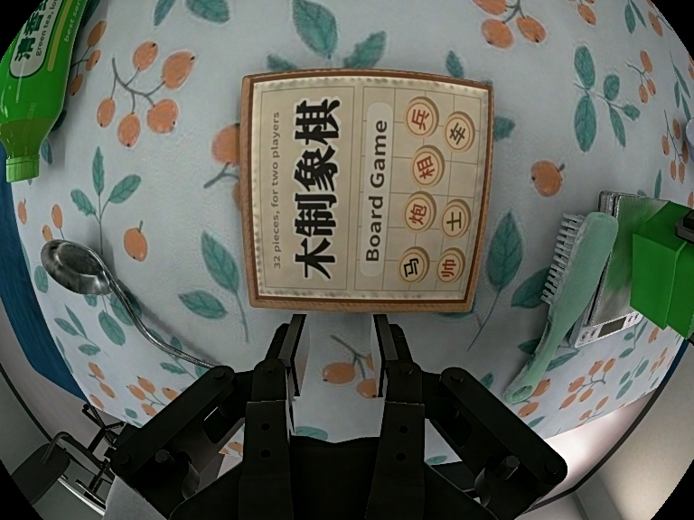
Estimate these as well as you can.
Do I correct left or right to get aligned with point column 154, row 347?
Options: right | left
left
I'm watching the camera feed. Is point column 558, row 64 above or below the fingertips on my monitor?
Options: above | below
above
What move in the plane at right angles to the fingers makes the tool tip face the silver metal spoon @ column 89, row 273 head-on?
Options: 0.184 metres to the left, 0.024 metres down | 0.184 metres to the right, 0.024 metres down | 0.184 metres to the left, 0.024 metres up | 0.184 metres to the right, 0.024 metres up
0.184 metres to the left, 0.024 metres up
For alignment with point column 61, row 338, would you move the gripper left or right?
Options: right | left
left
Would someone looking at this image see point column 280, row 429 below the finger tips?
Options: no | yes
yes
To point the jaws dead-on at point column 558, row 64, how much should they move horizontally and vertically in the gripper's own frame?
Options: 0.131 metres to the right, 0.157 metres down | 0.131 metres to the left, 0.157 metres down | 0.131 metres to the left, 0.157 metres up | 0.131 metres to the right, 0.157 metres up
0.131 metres to the right, 0.157 metres up
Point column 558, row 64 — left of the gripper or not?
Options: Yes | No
No
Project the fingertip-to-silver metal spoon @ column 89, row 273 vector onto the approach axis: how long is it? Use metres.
0.016 metres.
